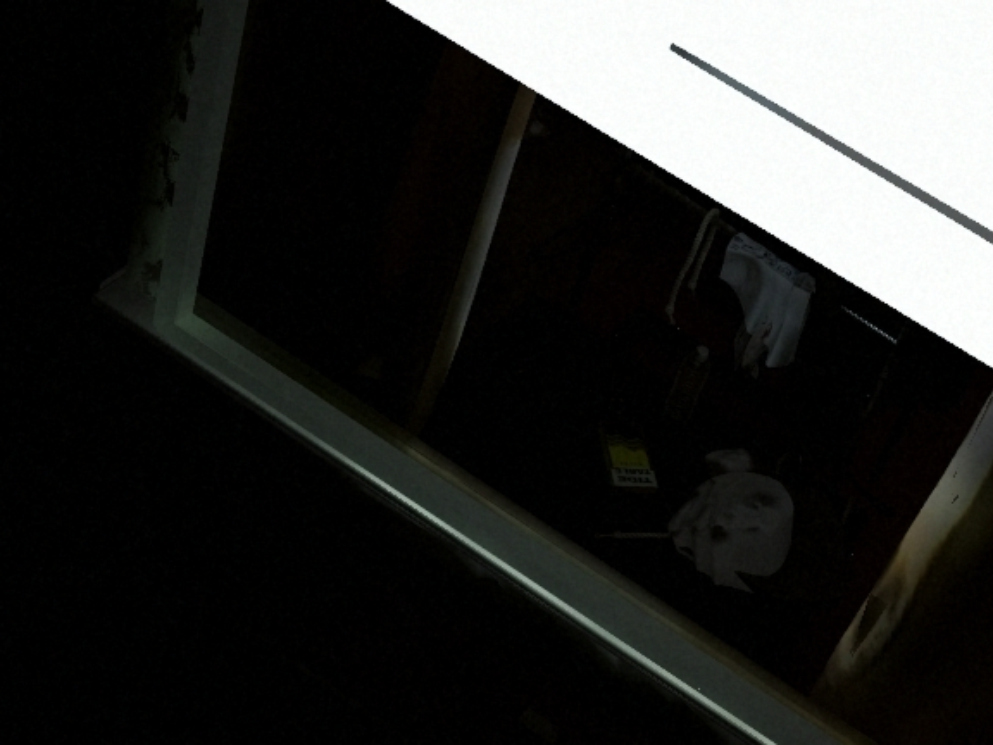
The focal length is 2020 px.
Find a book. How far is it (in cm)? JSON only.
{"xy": [623, 461], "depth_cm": 409.4}
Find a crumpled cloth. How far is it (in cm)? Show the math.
Pixel: (800, 542)
Opposite edges: (691, 494), (849, 582)
Apparent span = sqrt((849 - 691)**2 + (582 - 494)**2) = 181 px
Actual span ~ 35.9 cm
Depth = focal length * actual span / apparent span = 2020 * 35.9 / 181 = 400.7 cm
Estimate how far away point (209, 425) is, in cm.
403.9
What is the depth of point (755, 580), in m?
3.956
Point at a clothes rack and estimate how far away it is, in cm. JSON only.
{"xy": [878, 388], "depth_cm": 404.1}
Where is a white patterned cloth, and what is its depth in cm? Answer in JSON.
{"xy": [778, 313], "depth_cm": 408.8}
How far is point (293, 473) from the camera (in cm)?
423.0
